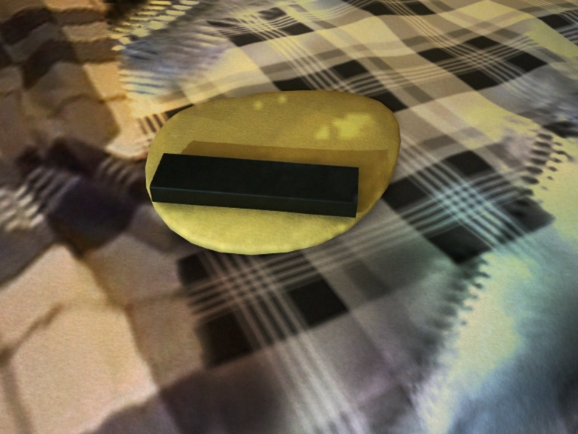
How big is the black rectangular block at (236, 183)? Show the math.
Actual span: about 16.8 cm
Edge pixels: (152, 177), (358, 192)
Apparent span = sqrt((358 - 152)^2 + (192 - 177)^2) = 207 px
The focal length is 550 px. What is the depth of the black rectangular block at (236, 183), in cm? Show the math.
Depth = focal length * actual span / apparent span = 550 * 16.8 / 207 = 44.6 cm
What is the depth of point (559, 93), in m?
0.62
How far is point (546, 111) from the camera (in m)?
0.59
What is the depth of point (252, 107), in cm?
56.7
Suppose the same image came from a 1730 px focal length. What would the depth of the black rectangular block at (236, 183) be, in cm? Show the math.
Depth = focal length * actual span / apparent span = 1730 * 16.8 / 207 = 140.4 cm
